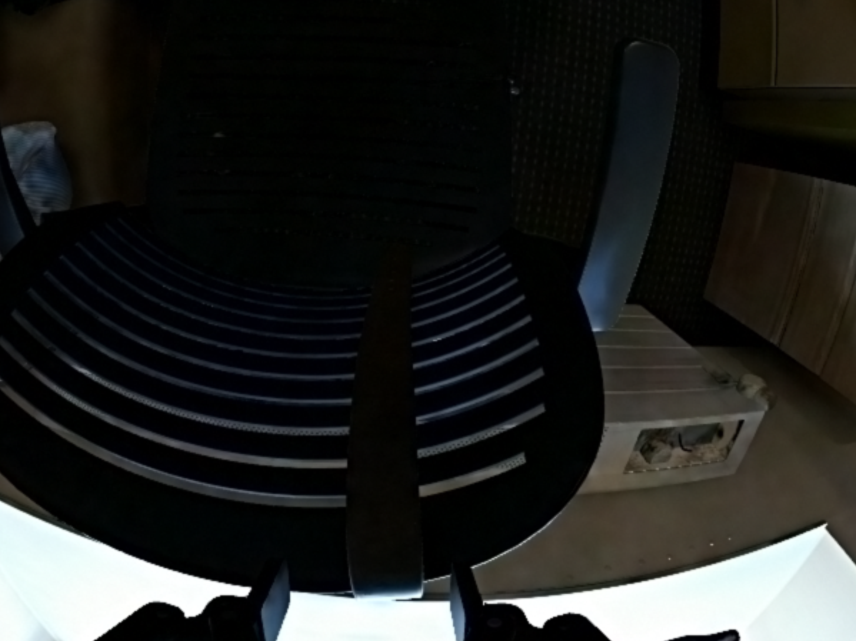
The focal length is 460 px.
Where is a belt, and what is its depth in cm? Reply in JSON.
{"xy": [383, 537], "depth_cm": 19.7}
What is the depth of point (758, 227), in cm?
83.4
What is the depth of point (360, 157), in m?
0.601
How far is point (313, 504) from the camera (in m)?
0.487
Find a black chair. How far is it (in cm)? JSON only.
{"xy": [523, 270], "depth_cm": 36.0}
